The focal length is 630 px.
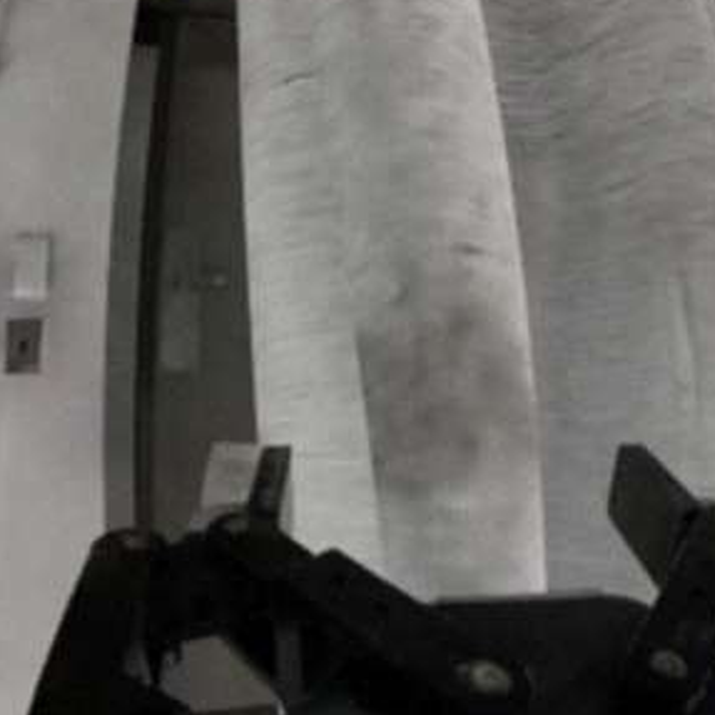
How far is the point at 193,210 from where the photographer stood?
1729 millimetres

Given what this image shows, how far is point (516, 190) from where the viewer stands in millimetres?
278

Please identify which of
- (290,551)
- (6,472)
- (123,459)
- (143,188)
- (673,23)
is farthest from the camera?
(143,188)

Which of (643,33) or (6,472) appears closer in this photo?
(643,33)

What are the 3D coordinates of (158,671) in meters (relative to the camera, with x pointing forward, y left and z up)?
(0.101, 0.036, -0.056)

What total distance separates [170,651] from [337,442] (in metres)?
0.130

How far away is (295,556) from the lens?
0.103 m

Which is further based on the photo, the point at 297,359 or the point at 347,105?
the point at 297,359

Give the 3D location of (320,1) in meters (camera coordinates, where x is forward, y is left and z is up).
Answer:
(0.172, 0.009, 0.108)

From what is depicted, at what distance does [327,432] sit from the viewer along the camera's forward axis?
233mm

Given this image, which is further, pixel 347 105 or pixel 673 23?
pixel 673 23

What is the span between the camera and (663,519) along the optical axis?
0.426ft

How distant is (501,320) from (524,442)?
31 mm

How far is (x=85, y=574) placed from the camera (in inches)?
3.70

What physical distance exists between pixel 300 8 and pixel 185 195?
1.579 metres

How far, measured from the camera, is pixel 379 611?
0.273 feet

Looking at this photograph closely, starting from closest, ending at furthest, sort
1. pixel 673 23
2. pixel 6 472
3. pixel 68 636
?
pixel 68 636
pixel 673 23
pixel 6 472

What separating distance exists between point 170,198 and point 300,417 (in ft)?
5.327

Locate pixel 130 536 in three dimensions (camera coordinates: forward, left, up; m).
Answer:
(0.105, 0.041, -0.032)

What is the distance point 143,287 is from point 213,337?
23.6cm

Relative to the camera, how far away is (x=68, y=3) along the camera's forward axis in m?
1.275

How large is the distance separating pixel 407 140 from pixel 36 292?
1.172 metres

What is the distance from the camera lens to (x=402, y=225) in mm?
151
